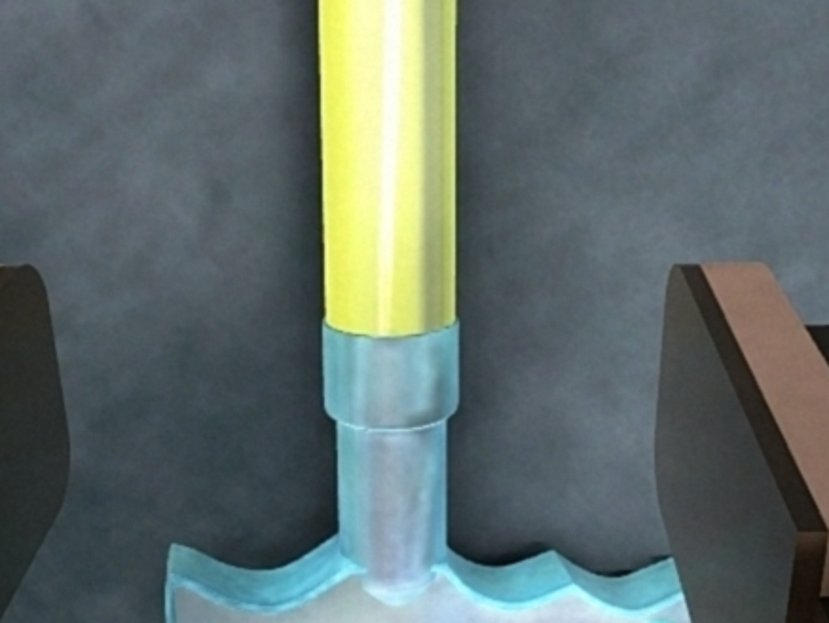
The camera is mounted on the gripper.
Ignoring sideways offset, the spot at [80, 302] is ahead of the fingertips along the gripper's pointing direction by 8.2 centimeters.
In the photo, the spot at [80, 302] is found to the left of the gripper.
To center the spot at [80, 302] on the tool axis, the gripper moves 5.0 centimeters to the left and 3.1 centimeters down.
